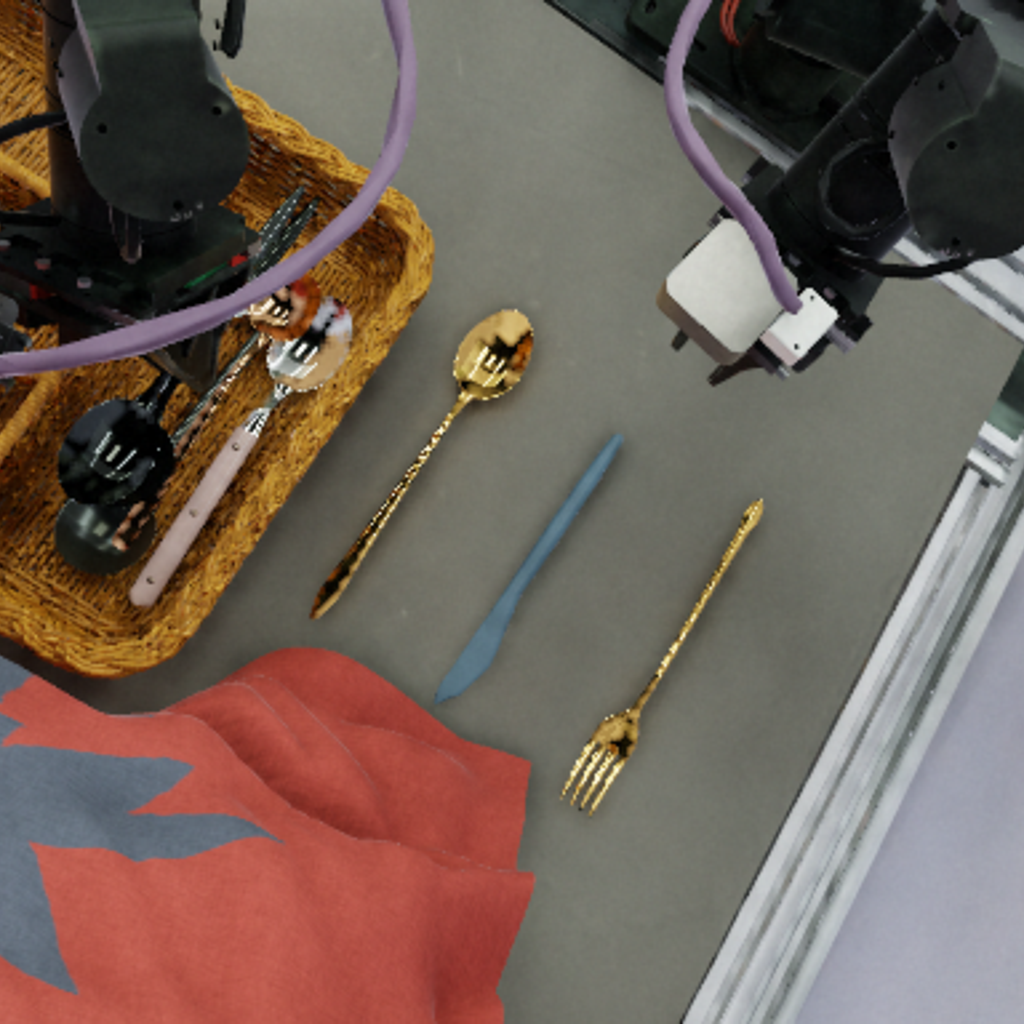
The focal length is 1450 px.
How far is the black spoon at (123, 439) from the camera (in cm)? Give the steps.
Actual size ≈ 3.8 cm
Edge pixels: (92, 408), (151, 467)
Size in the image = √((151 − 92)² + (467 − 408)²) = 83 px
Depth = focal length × actual size / size in the image = 1450 × 3.8 / 83 = 66.4 cm
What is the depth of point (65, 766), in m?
0.555
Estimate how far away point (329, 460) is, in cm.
79.4
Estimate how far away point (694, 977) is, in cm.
78.4
